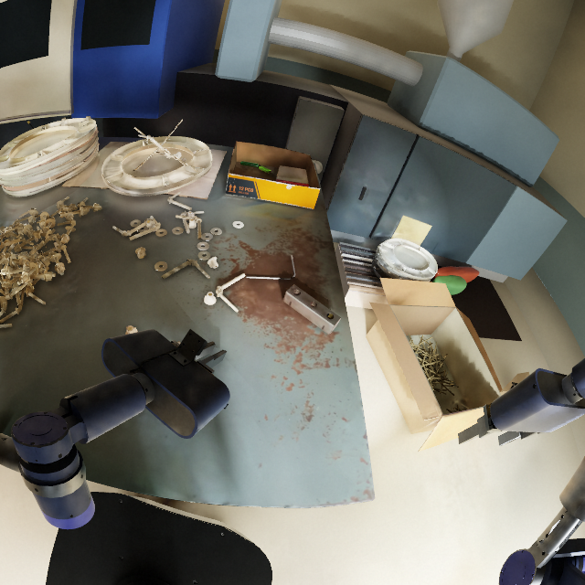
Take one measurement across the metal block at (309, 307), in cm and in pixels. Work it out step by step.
Real size ≈ 12.1 cm
Endpoints: (286, 291), (336, 326)
Size in the image = √((336 − 286)² + (326 − 291)²) = 61 px
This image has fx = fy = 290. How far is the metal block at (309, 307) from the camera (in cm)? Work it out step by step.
Depth = focal length × real size / size in the image = 290 × 12.1 / 61 = 57.5 cm
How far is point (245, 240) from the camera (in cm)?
70.8
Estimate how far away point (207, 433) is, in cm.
39.2
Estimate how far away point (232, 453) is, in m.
0.381
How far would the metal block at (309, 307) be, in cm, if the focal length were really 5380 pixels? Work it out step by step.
Depth = focal length × real size / size in the image = 5380 × 12.1 / 61 = 1067.2 cm
